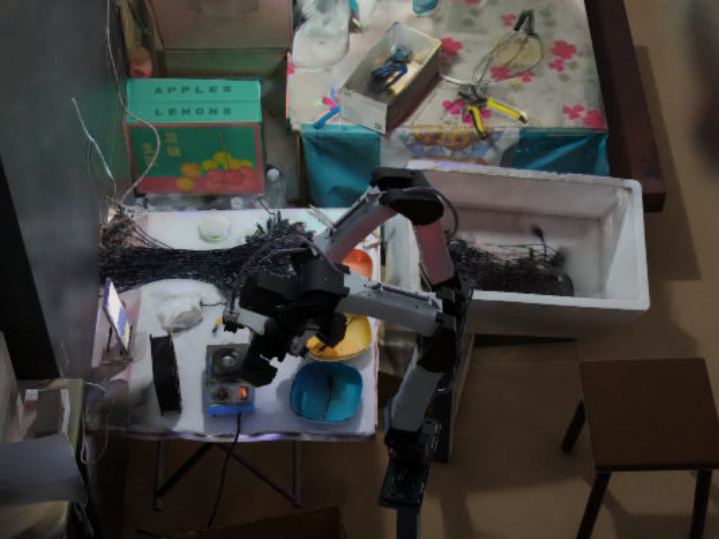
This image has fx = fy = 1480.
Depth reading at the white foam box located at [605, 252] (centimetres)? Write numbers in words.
Three hundred sixty-one centimetres.
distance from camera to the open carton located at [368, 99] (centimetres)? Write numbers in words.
Three hundred thirty-seven centimetres.
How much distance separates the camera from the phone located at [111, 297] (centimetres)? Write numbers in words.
Two hundred ninety-two centimetres.
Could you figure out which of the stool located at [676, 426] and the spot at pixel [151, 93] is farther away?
The spot at pixel [151, 93].
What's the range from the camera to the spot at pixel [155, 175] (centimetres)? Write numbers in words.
Three hundred sixty-seven centimetres.
